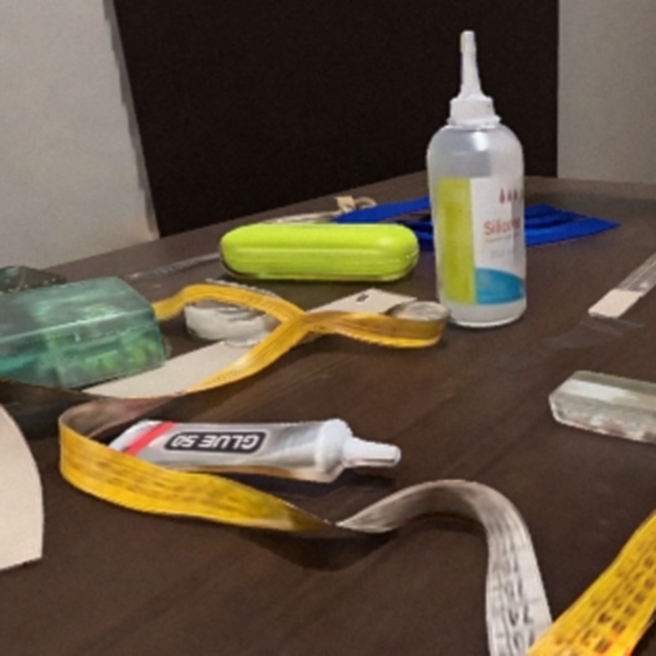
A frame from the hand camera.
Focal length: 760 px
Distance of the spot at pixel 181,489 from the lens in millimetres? Approximately 307 millimeters.
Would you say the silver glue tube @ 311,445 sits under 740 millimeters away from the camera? Yes.
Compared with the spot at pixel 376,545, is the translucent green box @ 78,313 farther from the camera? Yes.
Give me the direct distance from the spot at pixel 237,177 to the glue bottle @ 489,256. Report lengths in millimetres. Approximately 499 millimeters.
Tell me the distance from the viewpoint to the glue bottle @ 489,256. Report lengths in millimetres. Approximately 453 millimeters.
